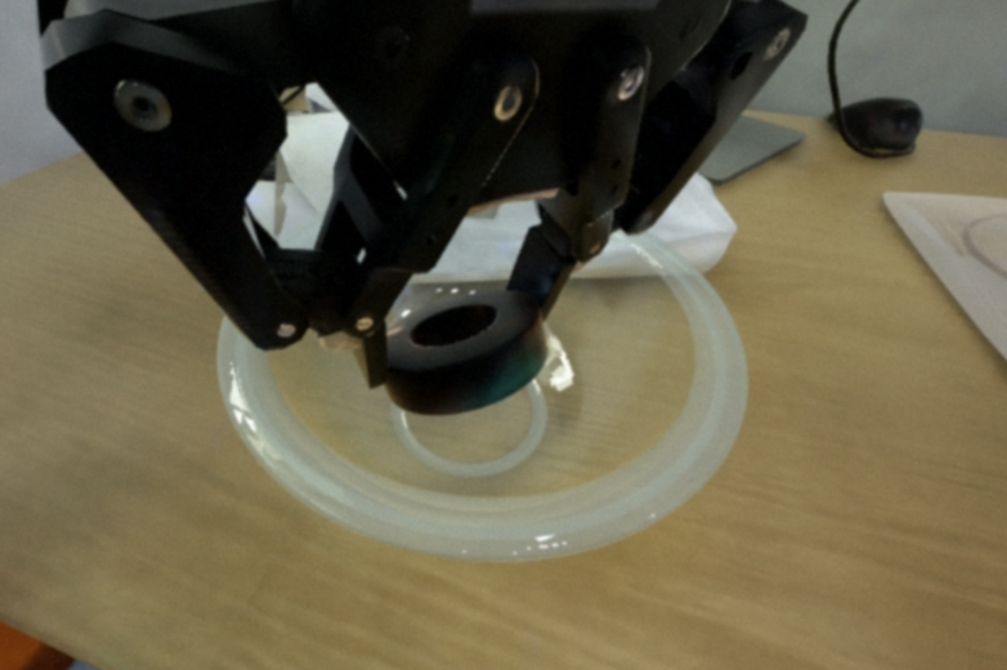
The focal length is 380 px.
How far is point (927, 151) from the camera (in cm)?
43.6
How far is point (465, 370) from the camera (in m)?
0.117
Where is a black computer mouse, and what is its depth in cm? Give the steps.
Pixel: (898, 120)
Edges: (882, 96), (882, 151)
Span in pixels = 151 - 96 = 55 px
Real span ~ 6.4 cm
Depth = focal length * real span / span in pixels = 380 * 6.4 / 55 = 44.2 cm
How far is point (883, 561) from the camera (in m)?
0.152
